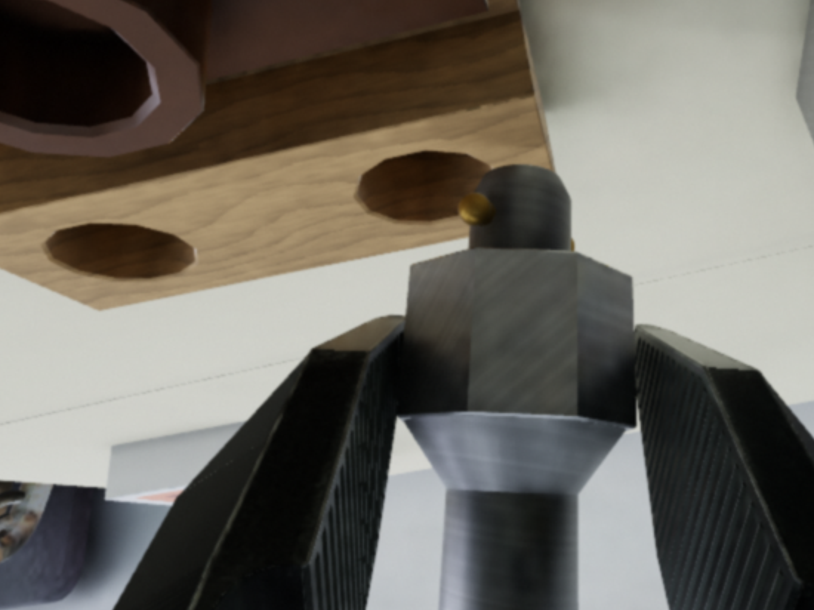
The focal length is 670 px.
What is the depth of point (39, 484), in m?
0.640
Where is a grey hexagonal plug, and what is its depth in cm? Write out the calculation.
Position in the image: (512, 341)
Edges: (398, 396), (636, 396)
Size in the image = 636 - 398 = 238 px
True size ≈ 3.0 cm
Depth = focal length · true size / size in the image = 670 · 3.0 / 238 = 8.4 cm
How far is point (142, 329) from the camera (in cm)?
24.8
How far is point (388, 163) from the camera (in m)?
0.143
